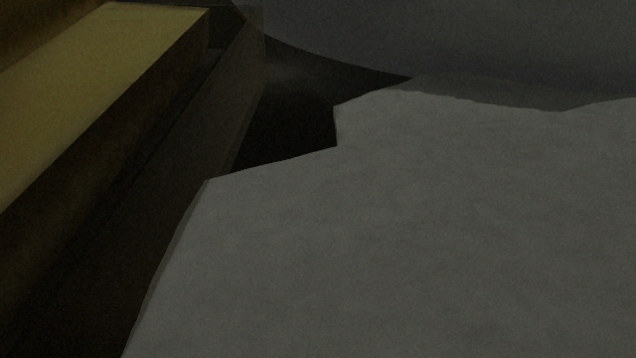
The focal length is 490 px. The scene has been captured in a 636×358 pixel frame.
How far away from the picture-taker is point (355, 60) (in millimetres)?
237

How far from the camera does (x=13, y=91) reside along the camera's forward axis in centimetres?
11.1

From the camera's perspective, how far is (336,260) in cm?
10.0

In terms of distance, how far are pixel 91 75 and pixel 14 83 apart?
1.8 centimetres

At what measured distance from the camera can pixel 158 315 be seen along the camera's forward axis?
0.090 m

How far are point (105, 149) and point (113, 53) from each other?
0.040m

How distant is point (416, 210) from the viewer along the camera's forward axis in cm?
11.3

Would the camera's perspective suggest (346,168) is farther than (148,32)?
No

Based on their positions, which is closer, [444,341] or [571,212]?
[444,341]

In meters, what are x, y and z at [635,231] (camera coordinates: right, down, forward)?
(0.068, 0.011, 0.104)

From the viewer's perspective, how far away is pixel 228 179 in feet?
0.426

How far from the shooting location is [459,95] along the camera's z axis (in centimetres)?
18.8

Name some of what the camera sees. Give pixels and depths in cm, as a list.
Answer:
- clear amenity tray (105,298): 7.5 cm

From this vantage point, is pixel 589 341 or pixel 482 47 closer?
pixel 589 341

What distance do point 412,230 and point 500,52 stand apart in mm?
117

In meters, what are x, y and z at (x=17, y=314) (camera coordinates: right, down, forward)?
(-0.048, 0.022, 0.078)

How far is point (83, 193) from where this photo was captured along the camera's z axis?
0.097 m

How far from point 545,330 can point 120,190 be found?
89mm
